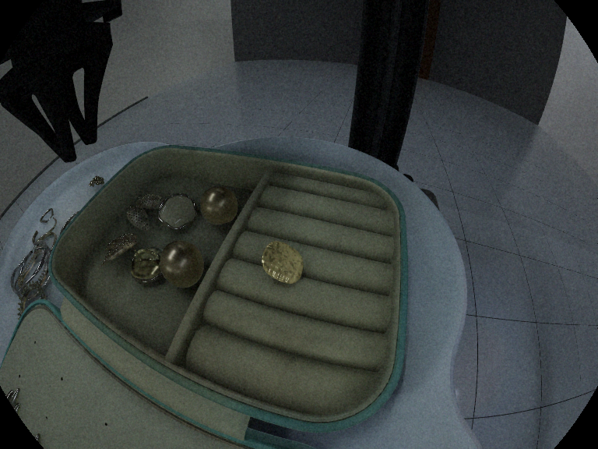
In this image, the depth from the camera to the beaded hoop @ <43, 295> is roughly 3 inches.
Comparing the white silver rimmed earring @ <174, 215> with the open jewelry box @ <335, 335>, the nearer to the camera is the open jewelry box.
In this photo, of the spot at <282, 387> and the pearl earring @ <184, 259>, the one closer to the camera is the spot at <282, 387>.
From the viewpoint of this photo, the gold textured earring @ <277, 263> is 3 inches away.
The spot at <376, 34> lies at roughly 10 inches from the camera.
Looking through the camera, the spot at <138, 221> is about 4 inches away.
